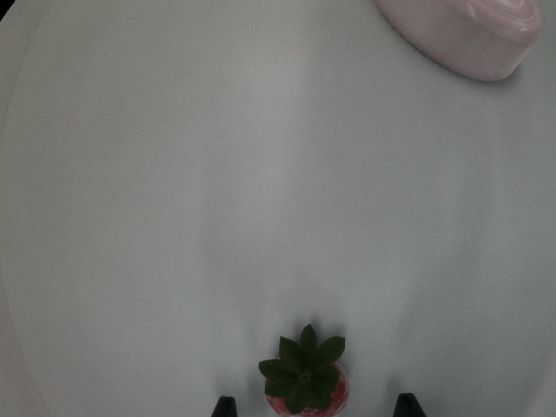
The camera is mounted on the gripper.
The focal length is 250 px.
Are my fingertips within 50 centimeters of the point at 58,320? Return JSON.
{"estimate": true}
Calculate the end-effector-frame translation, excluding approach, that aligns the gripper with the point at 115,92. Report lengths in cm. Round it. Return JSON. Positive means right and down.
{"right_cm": -13, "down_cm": -17}
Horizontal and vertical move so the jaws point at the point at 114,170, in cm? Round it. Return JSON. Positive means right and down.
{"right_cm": -12, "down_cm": -12}
